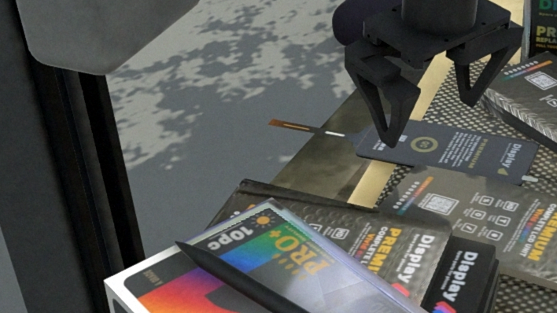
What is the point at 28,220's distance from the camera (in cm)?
108.2

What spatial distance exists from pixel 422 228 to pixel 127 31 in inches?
12.27

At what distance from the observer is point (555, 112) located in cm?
89.3

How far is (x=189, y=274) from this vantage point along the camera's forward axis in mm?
485

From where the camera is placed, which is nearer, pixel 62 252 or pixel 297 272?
pixel 297 272

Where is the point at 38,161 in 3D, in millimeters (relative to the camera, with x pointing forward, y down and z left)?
(1017, 5, 238)

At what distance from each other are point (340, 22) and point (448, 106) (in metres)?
1.71

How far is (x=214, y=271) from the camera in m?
0.47

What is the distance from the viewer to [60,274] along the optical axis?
1111 mm

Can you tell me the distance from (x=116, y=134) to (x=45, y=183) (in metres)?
0.09

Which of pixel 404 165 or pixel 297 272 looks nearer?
pixel 297 272

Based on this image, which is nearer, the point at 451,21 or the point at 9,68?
the point at 451,21

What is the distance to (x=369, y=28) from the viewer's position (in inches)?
29.27

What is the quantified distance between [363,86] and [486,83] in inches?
4.41

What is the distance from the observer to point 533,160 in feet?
2.87

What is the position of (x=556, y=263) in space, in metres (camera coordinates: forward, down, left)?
(0.751, 0.082, -0.214)

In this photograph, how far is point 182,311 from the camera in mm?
464
